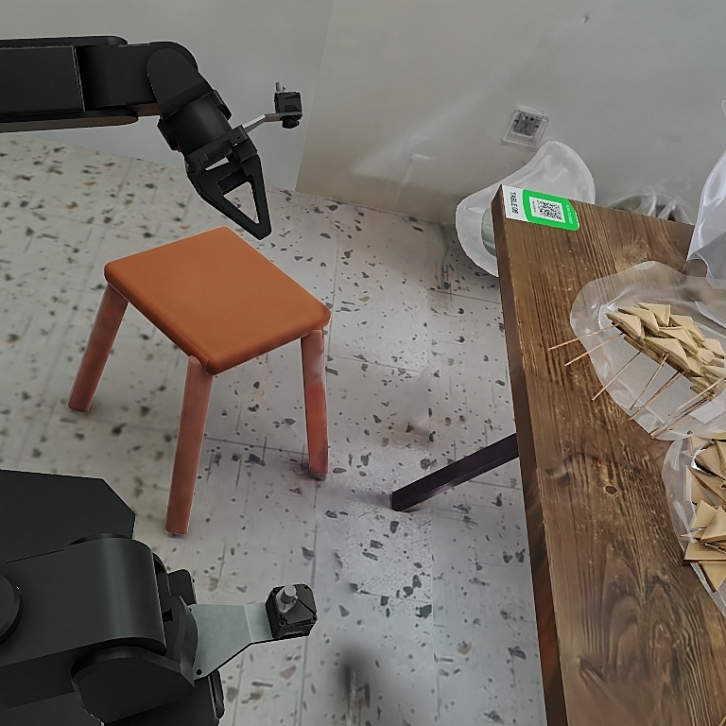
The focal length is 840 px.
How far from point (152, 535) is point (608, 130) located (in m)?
1.542

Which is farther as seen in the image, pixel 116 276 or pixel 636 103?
pixel 636 103

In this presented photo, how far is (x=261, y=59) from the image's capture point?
2.105 meters

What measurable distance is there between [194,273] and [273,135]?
929 mm

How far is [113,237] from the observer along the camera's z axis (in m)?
2.111

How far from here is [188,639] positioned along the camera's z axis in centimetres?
48.5

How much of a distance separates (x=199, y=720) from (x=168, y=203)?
6.260 ft

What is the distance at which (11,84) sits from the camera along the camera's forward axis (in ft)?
2.569

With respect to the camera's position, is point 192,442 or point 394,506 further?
point 394,506

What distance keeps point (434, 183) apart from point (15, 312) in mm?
1161

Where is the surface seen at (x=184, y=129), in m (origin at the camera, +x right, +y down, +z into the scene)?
(-0.175, -0.230, 0.825)

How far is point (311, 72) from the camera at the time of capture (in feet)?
6.978

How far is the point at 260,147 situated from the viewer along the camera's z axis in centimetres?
229.8

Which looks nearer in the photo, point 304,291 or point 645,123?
point 304,291

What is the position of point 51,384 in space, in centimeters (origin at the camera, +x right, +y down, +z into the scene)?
(-66.1, 4.5, 177.9)

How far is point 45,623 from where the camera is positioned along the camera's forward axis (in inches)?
16.58

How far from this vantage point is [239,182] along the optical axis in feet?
2.857
